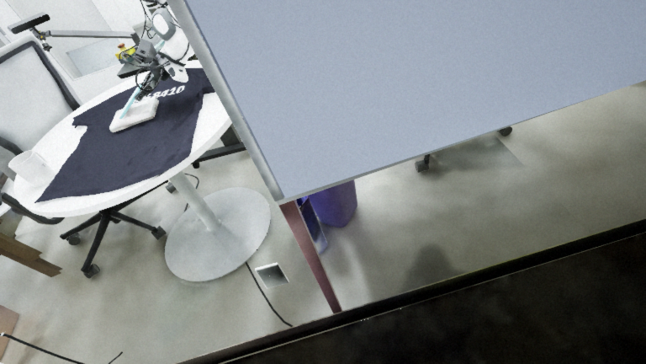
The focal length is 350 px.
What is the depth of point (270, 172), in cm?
78.8
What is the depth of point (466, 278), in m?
1.279
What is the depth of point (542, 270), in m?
1.298
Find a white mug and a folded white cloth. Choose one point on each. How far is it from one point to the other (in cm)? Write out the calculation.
White mug: pixel (30, 172), depth ≈ 114.3 cm
Folded white cloth: pixel (140, 109), depth ≈ 132.3 cm
Offset in the image plane ≈ 36.5 cm
Depth offset = 132.3 - 114.3 = 18.0 cm
Total distance = √(offset in the image plane² + depth offset²) = √(36.5² + 18.0²) = 40.7 cm
